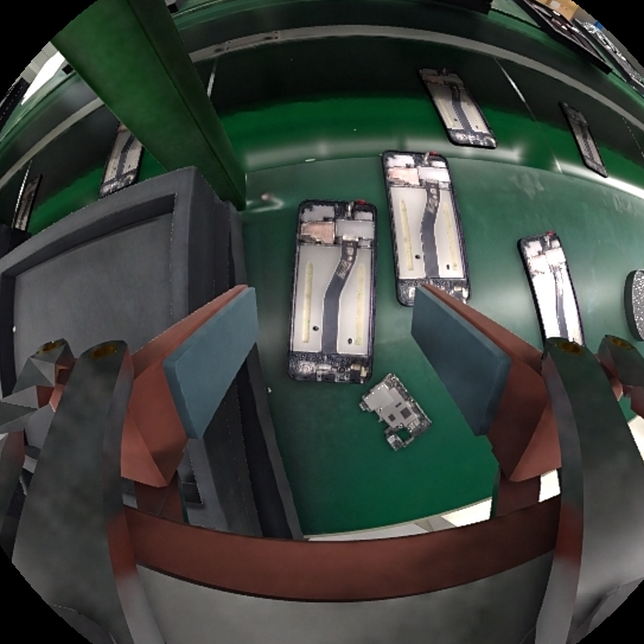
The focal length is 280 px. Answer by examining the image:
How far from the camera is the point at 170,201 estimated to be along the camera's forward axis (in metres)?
0.148

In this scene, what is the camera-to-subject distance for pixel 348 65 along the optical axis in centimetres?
28.1

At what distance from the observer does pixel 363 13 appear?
29.3cm

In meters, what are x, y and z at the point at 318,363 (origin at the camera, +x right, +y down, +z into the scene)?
(-0.003, 0.036, 0.238)

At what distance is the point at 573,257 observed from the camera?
241 millimetres

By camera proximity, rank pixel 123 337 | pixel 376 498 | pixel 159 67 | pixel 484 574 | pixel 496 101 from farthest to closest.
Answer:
pixel 496 101, pixel 376 498, pixel 123 337, pixel 159 67, pixel 484 574

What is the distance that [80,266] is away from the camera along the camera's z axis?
16.5 centimetres

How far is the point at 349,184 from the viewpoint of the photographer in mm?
254

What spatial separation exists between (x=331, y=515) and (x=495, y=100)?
60.6 centimetres

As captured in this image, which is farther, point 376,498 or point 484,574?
point 376,498

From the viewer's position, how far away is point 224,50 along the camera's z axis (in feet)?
0.933

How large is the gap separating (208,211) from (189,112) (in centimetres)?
6.9

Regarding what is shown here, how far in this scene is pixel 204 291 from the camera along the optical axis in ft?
0.516

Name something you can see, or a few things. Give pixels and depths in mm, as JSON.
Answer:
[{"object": "round grey tray", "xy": [635, 314], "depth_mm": 220}]

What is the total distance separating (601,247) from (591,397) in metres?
0.446

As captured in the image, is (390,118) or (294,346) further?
(390,118)

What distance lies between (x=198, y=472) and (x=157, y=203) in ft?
0.545

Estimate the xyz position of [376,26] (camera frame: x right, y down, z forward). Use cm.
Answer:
(8.7, -52.5, 28.1)
